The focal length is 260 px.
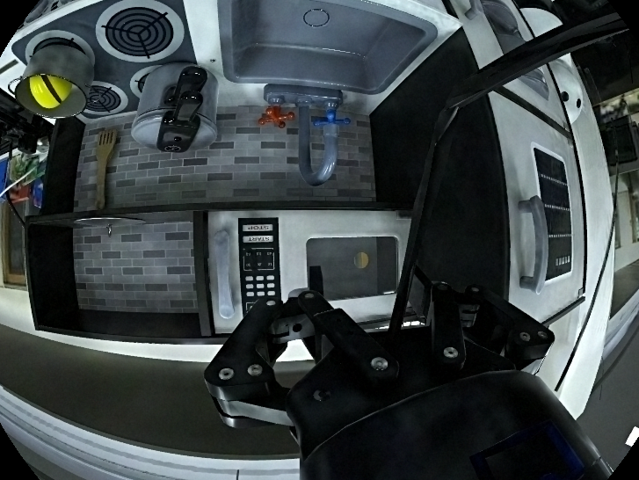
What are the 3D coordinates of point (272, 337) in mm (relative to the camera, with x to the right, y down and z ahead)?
(-23, 47, 117)

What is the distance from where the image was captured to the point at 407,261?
86 mm

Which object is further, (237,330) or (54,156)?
(54,156)

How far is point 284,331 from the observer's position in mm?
117

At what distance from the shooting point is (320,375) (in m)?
0.075

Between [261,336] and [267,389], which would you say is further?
[261,336]

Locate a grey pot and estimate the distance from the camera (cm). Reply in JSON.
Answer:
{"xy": [183, 75], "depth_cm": 19.6}

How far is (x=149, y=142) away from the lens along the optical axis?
0.967 feet

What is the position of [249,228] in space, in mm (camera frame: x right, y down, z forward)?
(-84, -14, 297)

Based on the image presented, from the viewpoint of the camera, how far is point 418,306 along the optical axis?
0.138 metres

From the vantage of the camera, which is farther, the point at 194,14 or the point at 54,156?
the point at 54,156

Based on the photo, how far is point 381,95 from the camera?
0.387m

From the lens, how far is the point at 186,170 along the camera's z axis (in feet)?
1.262

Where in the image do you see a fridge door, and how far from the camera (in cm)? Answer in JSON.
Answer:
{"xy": [525, 143], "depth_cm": 21.9}

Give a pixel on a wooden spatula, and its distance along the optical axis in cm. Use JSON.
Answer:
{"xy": [108, 145], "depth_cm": 33.2}

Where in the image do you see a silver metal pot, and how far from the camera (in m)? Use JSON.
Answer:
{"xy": [85, 75], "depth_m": 0.175}

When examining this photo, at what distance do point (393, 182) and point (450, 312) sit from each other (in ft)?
1.124

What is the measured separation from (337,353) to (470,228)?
9.14 inches

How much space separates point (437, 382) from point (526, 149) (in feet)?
0.976

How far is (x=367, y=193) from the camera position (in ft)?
1.520

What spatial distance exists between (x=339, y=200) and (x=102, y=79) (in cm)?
45.4
